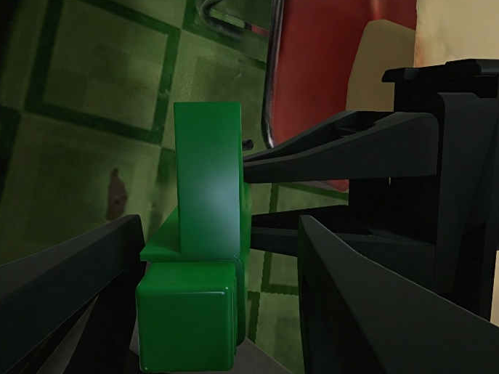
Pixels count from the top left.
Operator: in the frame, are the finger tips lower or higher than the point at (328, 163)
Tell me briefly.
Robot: In the frame, the finger tips appear lower than the point at (328, 163).
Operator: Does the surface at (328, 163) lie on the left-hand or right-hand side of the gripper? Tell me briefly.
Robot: The lateral correction needed for the surface at (328, 163) is to the right.
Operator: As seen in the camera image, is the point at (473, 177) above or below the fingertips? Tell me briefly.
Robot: The point at (473, 177) appears above the fingertips in the camera image.
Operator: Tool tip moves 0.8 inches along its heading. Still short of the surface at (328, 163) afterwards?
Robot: Yes
